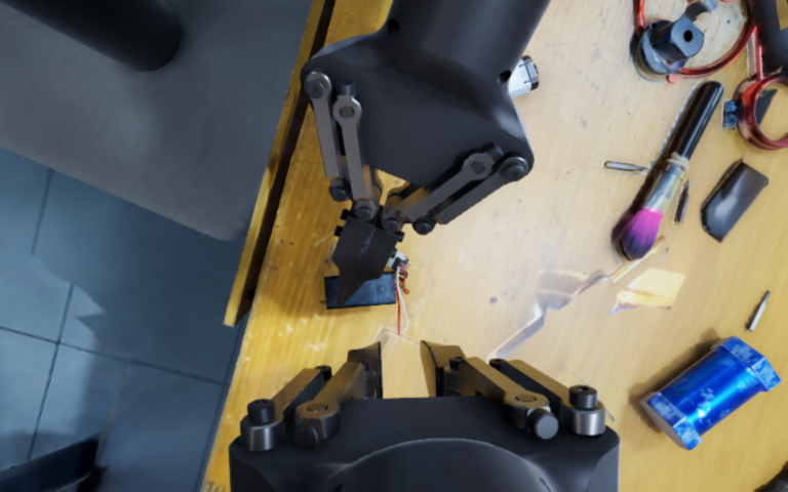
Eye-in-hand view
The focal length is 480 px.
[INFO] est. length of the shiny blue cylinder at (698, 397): 7 cm
